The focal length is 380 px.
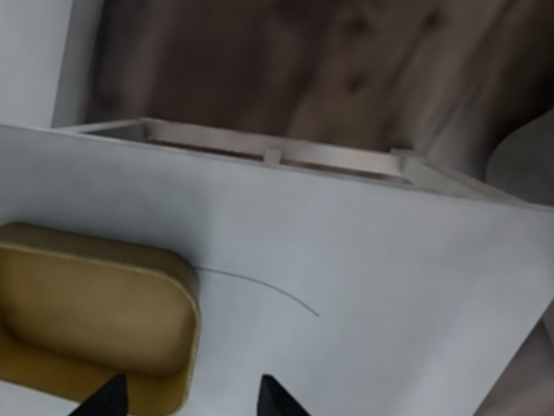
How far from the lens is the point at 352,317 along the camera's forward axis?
0.246m

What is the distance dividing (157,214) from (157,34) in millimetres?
486

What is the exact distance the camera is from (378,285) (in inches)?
9.49

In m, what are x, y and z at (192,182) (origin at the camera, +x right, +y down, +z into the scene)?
(-0.051, -0.012, 0.229)

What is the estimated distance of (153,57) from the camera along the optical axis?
64.2cm

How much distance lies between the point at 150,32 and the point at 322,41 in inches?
9.78

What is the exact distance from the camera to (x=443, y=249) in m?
0.236

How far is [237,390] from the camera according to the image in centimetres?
26.1

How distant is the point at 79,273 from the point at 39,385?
8.6cm

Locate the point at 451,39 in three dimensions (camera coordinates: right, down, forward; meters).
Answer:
(0.203, -0.189, 0.637)

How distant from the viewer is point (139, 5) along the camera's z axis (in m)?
0.630

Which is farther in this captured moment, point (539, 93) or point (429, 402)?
point (539, 93)

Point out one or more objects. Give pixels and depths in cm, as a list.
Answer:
- yellow-brown rectangular container (66, 309): 24.2 cm

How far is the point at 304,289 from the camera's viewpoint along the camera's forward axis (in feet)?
0.794

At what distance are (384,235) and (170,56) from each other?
521mm

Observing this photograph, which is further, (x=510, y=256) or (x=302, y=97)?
(x=302, y=97)

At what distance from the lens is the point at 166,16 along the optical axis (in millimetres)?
632

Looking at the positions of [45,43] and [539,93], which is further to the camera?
[539,93]
